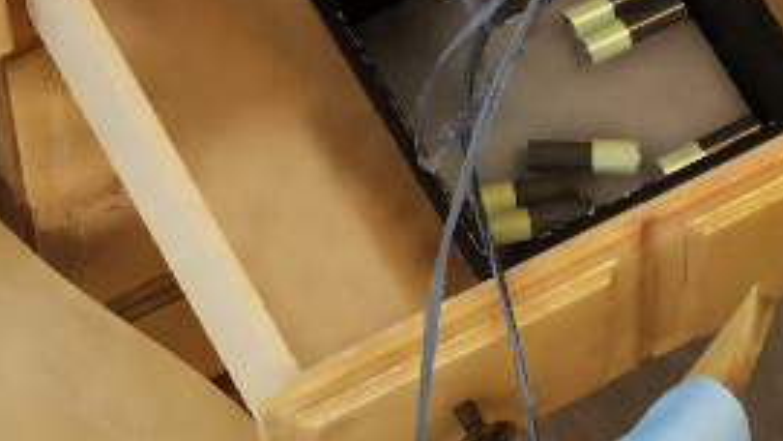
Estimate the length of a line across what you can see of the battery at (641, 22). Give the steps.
Actual size: about 5.0 cm
Edge pixels: (583, 52), (683, 2)
Apparent size = sqrt((683 - 583)^2 + (52 - 2)^2) = 112 px
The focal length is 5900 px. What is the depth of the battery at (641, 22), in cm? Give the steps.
Distance from the camera = focal length * actual size / apparent size = 5900 * 5.0 / 112 = 263.4 cm
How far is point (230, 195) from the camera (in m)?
2.58
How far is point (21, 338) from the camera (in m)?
2.75
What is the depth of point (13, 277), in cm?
276.3
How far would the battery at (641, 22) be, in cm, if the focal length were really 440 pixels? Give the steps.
Distance from the camera = focal length * actual size / apparent size = 440 * 5.0 / 112 = 19.6 cm
